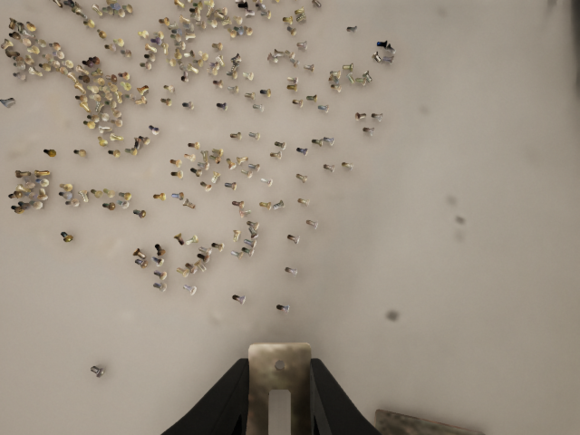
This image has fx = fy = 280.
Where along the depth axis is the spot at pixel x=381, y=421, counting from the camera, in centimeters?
11.6 centimeters
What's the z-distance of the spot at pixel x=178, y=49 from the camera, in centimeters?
15.5 centimeters
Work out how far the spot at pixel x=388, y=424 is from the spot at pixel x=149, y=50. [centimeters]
21.9 centimeters
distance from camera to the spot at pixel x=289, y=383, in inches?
3.5 inches
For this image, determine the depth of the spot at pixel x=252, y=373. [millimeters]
90 millimeters
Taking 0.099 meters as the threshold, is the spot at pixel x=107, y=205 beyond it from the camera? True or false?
True
